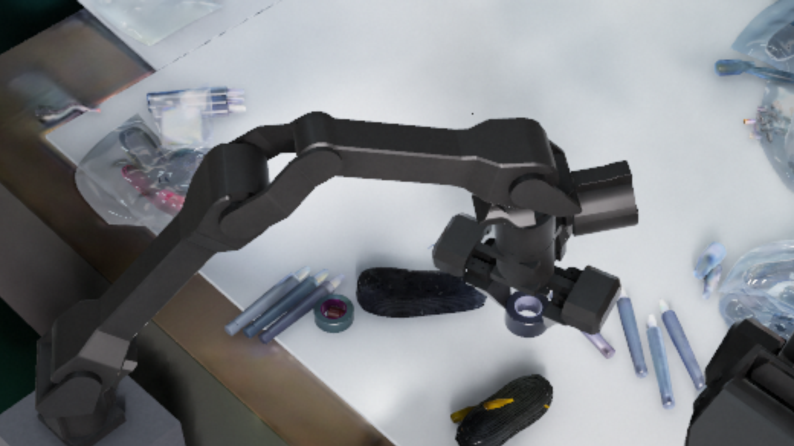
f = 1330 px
* **depth of the dark blue pen located at x=637, y=356:** 1.44 meters.
* **the yellow tipped cable located at x=522, y=405 real-world length:** 0.12 meters.
* **distance camera to the yellow tipped cable located at x=522, y=405:** 1.37 meters.
* **width (the yellow tipped cable located at x=522, y=405):** 0.05 meters.
